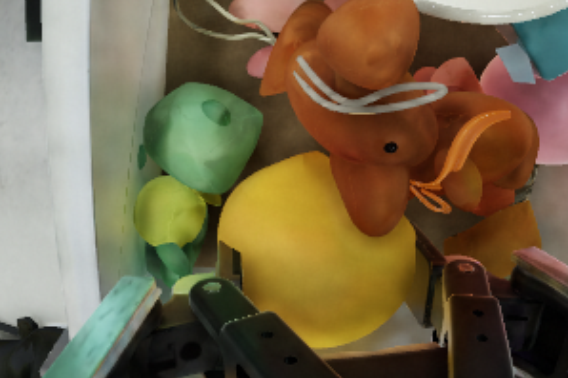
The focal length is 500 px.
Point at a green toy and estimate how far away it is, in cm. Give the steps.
Pixel: (199, 144)
Endpoints: (145, 243), (221, 89)
Span in the image = √((221 - 145)² + (243 - 89)²) = 172 px
Actual span ≈ 5.3 cm
Depth = focal length · actual span / span in the image = 500 · 5.3 / 172 = 15.4 cm
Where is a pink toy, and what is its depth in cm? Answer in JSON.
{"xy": [273, 16], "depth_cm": 14.9}
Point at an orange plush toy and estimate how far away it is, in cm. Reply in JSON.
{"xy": [361, 134], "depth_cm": 11.2}
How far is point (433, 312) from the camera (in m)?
0.14
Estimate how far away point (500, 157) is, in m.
0.12
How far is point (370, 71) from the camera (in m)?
0.09
